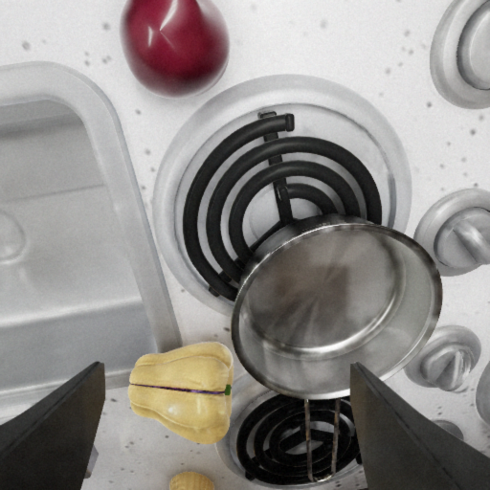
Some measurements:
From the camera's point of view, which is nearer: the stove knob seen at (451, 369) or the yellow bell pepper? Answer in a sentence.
The yellow bell pepper is in front.

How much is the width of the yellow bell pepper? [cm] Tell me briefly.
Approximately 5.5 cm.

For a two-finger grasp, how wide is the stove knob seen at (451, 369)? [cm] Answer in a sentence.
I'd say 3.4 cm.

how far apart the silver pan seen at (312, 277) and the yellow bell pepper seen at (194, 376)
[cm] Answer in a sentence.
I get 7.8 cm.

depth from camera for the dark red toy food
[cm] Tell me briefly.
Depth: 11.2 cm.

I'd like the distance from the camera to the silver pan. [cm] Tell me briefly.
Somewhere near 17.7 cm.

